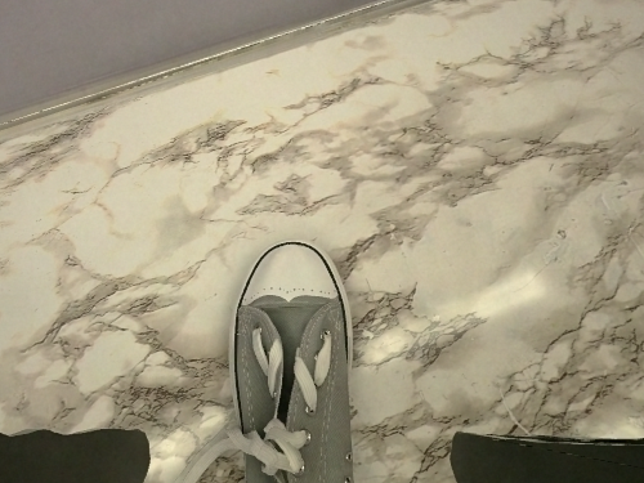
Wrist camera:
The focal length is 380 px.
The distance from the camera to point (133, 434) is 9.5 cm.
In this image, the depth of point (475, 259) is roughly 32.5 cm.
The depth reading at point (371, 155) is 36.4 cm.
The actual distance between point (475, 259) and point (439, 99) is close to 16.7 cm.
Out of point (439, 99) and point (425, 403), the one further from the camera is point (439, 99).
